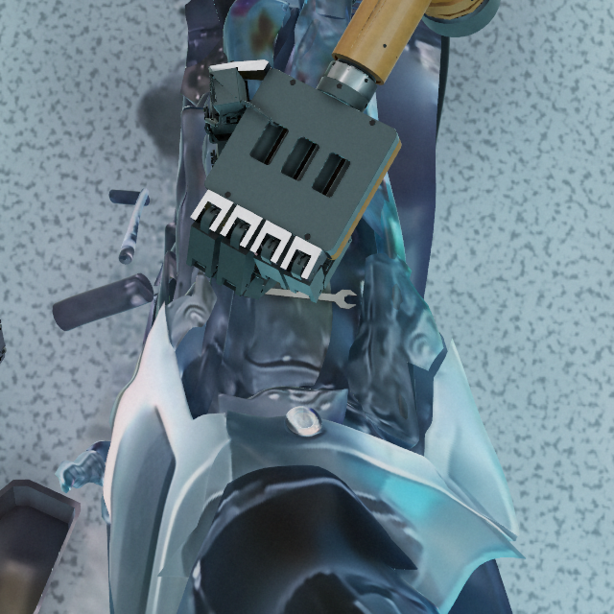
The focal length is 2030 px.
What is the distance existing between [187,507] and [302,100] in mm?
357

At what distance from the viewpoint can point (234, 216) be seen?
66.30 inches

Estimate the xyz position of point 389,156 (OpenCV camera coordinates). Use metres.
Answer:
(0.068, -0.125, 1.687)

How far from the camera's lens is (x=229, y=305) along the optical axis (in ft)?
6.280

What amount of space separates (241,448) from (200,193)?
368mm

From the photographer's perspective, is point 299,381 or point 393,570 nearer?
point 393,570

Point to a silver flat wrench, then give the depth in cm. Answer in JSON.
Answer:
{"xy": [339, 300], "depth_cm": 191.9}

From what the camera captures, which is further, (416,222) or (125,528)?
(416,222)

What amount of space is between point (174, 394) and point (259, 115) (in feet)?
0.926

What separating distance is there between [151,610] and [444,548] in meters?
0.251

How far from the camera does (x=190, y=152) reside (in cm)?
201.7

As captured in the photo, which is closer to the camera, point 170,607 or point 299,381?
point 170,607

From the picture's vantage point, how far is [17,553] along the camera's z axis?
253.4 cm

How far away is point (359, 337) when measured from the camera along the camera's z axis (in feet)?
6.315

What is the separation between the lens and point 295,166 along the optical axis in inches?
66.87

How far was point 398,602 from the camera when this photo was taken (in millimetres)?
1599

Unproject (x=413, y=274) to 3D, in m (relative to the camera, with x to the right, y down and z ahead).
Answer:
(0.118, -0.036, 2.237)

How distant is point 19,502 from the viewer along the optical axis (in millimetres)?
2544
